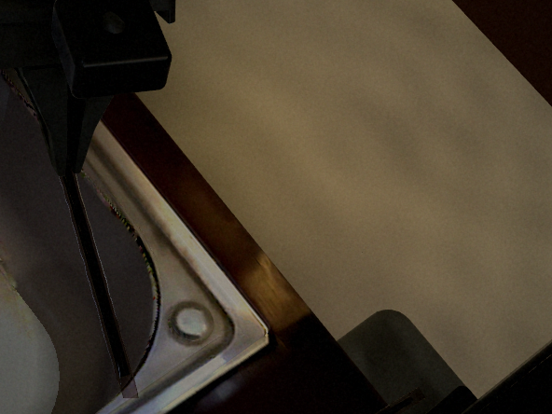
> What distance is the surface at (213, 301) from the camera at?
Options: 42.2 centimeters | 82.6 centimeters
82.6 centimeters
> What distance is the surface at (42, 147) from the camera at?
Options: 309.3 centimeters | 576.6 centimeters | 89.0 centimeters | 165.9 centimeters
89.0 centimeters
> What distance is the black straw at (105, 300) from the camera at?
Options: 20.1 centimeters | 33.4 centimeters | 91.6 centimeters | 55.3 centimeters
55.3 centimeters
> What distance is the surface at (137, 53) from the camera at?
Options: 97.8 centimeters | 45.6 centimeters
45.6 centimeters
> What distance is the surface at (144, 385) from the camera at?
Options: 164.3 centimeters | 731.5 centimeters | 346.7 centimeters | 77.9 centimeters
77.9 centimeters
